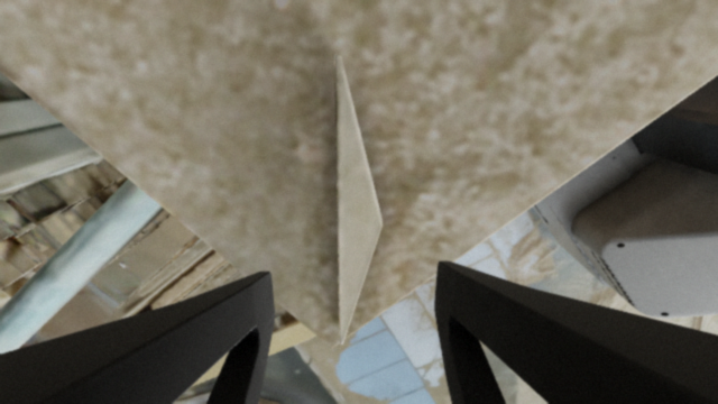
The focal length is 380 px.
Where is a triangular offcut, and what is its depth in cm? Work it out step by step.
Location: (364, 210)
Opposite edges: (336, 199), (376, 198)
Size in the image = √((376 − 336)² + (199 − 198)²) = 40 px
Actual size ≈ 1.2 cm
Distance = focal length × actual size ÷ size in the image = 380 × 1.2 ÷ 40 = 11.4 cm
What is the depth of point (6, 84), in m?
0.614
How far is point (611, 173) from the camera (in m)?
0.735
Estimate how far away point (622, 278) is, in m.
0.694
